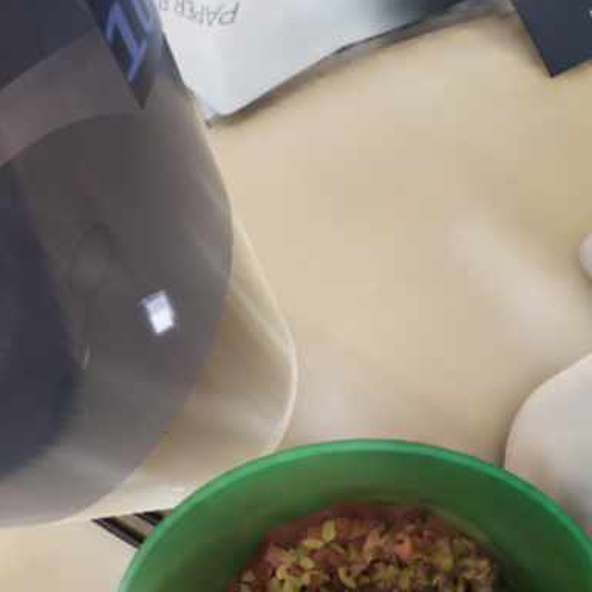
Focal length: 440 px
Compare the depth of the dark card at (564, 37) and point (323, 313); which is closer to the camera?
point (323, 313)
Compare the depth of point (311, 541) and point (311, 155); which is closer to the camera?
point (311, 541)
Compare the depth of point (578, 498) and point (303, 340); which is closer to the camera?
point (578, 498)
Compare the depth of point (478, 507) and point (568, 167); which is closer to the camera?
point (478, 507)
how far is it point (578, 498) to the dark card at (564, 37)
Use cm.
25.2
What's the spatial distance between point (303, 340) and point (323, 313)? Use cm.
1.3
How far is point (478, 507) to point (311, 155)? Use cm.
15.9
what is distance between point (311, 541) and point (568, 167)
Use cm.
19.3
